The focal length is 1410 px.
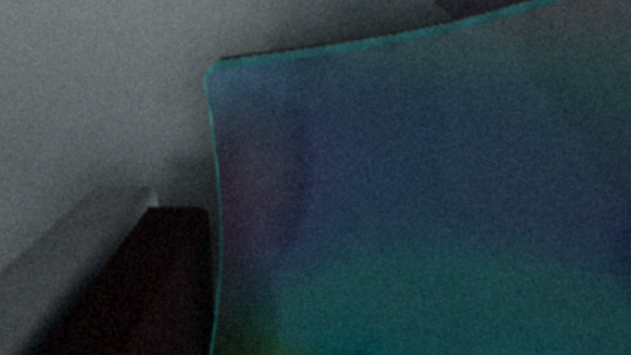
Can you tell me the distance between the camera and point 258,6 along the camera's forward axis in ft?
0.311

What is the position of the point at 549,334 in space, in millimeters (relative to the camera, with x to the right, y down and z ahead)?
(12, 8, 71)

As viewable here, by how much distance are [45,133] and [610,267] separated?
44 mm

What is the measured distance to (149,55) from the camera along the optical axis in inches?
3.80

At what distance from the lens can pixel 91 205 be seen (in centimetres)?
7.3

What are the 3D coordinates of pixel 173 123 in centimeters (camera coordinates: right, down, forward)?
(-1.0, -0.4, 9.8)

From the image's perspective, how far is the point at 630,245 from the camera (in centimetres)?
7.0

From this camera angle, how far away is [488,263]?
7.1 cm

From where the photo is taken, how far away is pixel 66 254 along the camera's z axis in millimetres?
66

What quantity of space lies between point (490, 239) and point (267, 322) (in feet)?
0.040

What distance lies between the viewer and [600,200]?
0.227ft

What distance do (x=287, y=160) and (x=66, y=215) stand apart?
0.011 metres

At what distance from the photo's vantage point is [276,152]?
2.76 inches

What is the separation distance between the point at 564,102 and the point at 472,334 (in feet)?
0.042

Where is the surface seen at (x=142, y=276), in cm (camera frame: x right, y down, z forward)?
(-0.8, 0.4, 6.4)

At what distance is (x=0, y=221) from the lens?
10.1cm
